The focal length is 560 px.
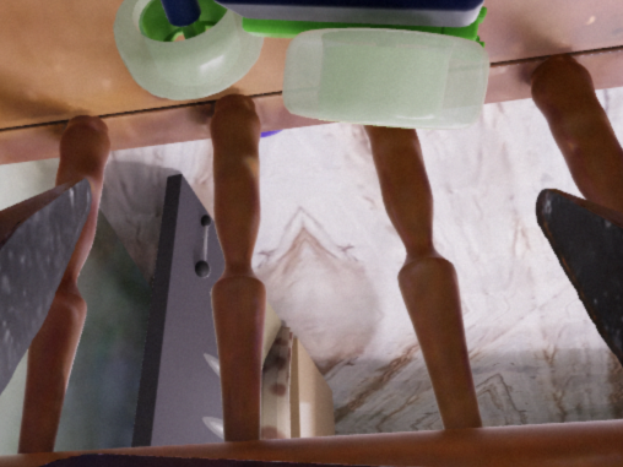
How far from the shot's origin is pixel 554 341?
5.964 ft

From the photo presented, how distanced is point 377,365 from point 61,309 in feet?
5.78

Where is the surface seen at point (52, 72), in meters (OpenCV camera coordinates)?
(-0.161, -0.100, 0.330)

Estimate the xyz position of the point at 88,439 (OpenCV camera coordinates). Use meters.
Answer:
(-0.424, 0.392, 1.029)

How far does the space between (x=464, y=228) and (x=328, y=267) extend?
0.33 meters

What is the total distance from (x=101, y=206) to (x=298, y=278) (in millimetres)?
529

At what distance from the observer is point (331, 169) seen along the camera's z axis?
1067 mm

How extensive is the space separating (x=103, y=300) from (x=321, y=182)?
513 millimetres

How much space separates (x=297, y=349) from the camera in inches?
66.66

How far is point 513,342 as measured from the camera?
1817 millimetres

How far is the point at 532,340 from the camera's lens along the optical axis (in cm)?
180.5

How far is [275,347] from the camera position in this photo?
4.845 feet

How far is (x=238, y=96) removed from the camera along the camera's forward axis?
1.178 feet

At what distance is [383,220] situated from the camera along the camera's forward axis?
1217 mm

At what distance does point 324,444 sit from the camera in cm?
23.8

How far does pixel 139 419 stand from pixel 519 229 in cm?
89.3

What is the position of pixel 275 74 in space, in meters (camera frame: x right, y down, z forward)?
(-0.023, -0.100, 0.350)

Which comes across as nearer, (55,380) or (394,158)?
(55,380)

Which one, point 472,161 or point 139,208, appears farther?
point 139,208

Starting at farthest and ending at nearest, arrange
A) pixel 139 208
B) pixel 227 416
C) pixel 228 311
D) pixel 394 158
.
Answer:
1. pixel 139 208
2. pixel 394 158
3. pixel 228 311
4. pixel 227 416

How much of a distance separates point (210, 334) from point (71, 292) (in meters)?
0.78

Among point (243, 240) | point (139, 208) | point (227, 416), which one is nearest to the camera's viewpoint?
point (227, 416)
